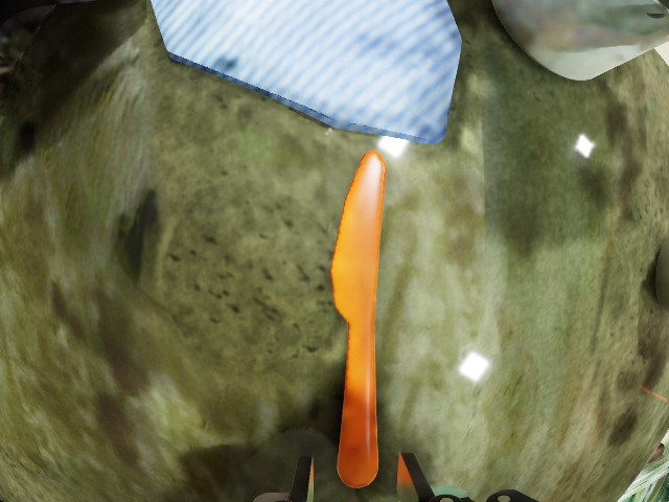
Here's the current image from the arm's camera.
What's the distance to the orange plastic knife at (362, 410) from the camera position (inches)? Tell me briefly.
5.7 inches.
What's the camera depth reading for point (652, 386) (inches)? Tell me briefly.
It's 6.2 inches away.
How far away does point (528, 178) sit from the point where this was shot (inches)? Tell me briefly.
Approximately 5.9 inches.
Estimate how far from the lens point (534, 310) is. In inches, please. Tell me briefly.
I'd estimate 6.0 inches.
